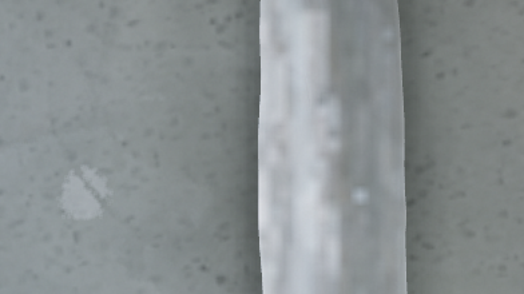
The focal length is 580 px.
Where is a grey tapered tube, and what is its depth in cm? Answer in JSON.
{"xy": [340, 98], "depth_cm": 15.9}
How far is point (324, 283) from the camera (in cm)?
16.0
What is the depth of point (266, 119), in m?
0.178
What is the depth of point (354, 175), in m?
0.158
